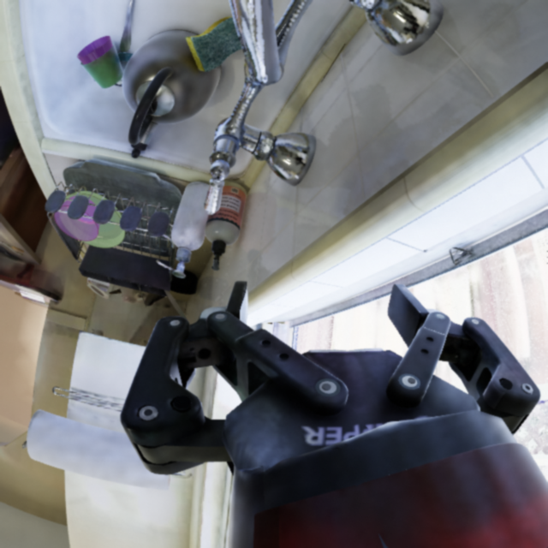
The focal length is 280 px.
Find the gripper displacement, left-right and up-down in the camera view, that aligns it with the sponge. Use centimeters.
Left 13.6 cm and up 28.9 cm.
Compared with the jaws, is the faucet spout on the left or the right?
Left.
For this image, determine the depth of the faucet spout. Use centimeters.
14.6 cm.
Are my finger tips less than 15 cm off from the point at (315, 139)? Return a boolean.
False
Q: in the end effector's frame, how should the end effector translate to align with the point at (431, 234)? Use centimeters.
Right 8.2 cm and up 3.4 cm.
Tell me whether the point at (424, 235) is left or right of the end effector.
Right.
In the direction the gripper is pointing, how far off is the sponge? Use centimeters.
29.8 cm.
